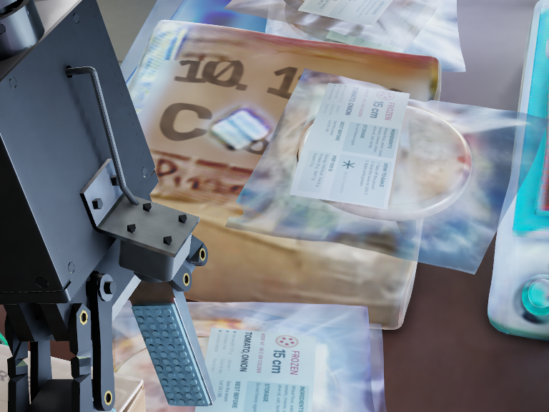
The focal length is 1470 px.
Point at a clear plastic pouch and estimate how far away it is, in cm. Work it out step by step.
Location: (352, 146)
Edge pixels: (266, 147), (513, 198)
Span in the image = √((513 - 266)² + (198 - 147)²) = 252 px
Actual span ≈ 19.0 cm
Distance = focal length × actual span / span in the image = 1470 × 19.0 / 252 = 110.8 cm
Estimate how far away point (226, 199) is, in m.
1.077
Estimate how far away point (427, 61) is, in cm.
121.8
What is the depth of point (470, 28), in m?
1.466
